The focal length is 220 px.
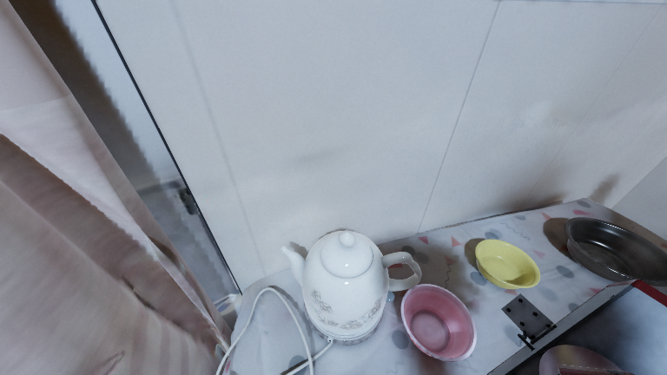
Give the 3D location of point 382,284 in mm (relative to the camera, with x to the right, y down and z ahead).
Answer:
(76, 150, 344)

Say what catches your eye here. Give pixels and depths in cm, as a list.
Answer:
- white power cord (308, 351): 33.9 cm
- white ceramic kettle (359, 314): 32.9 cm
- dark bowl (597, 241): 55.5 cm
- yellow bowl (518, 270): 49.2 cm

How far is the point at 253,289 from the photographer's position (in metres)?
0.464

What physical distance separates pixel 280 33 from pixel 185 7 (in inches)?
3.55

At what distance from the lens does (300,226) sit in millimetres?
440

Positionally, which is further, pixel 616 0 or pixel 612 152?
pixel 612 152

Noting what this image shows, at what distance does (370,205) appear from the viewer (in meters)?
0.471

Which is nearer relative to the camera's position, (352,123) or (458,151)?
(352,123)

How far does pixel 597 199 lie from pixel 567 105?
760 millimetres

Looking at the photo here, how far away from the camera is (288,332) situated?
0.402 meters

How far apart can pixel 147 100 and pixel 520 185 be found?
84.5cm

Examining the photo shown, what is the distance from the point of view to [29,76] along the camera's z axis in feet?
0.530

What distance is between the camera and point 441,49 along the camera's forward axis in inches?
12.62

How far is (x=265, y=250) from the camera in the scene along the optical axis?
0.446 meters

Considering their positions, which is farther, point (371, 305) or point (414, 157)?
point (414, 157)

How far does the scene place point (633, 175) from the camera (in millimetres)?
905

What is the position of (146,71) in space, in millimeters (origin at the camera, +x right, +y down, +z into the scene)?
(-194, -120, 230)

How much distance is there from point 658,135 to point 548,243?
0.673 meters
